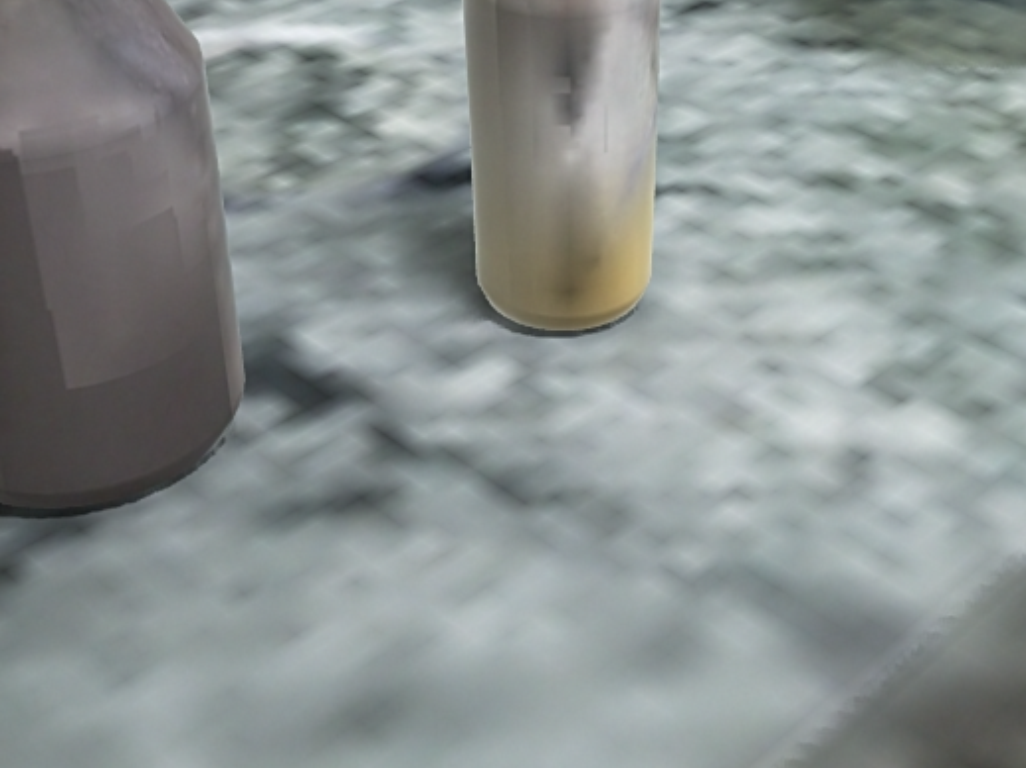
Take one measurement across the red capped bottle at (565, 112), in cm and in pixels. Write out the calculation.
Real size ≈ 4.2 cm
Edge pixels: (469, 112), (657, 112)
Size in pixels = 657 - 469 = 188 px
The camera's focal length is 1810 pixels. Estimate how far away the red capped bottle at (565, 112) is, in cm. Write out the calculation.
Distance = focal length × real size / size in pixels = 1810 × 4.2 / 188 = 40.4 cm
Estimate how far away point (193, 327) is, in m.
0.362
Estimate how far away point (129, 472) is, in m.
0.364
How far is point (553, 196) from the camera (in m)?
0.405
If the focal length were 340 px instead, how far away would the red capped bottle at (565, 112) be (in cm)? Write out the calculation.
Distance = focal length × real size / size in pixels = 340 × 4.2 / 188 = 7.6 cm
